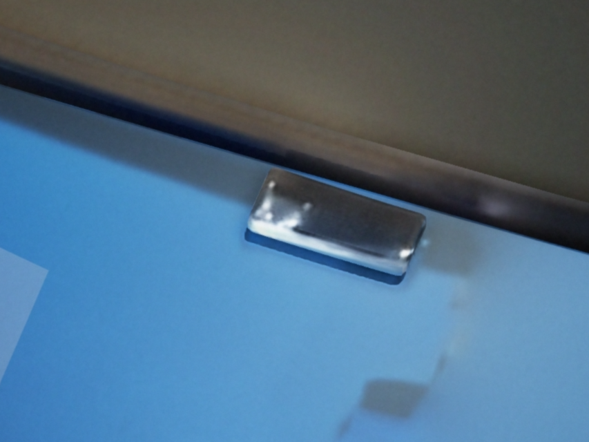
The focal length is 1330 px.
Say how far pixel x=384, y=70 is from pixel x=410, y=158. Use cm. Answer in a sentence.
The distance from pixel x=384, y=70 to pixel x=410, y=158 is 2.5 cm.

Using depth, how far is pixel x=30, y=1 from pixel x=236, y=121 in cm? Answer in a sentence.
Taking depth into account, pixel x=30, y=1 and pixel x=236, y=121 are 6.5 cm apart.

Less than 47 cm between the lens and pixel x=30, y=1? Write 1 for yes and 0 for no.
1

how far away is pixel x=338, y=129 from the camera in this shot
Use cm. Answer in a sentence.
Measured from the camera, pixel x=338, y=129 is 34.2 cm away.

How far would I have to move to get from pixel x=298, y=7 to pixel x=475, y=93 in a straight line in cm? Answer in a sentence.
The distance separating pixel x=298, y=7 and pixel x=475, y=93 is roughly 5.3 cm.

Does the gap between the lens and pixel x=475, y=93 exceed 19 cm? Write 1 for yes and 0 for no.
1

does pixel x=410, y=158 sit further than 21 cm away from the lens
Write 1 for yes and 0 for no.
1

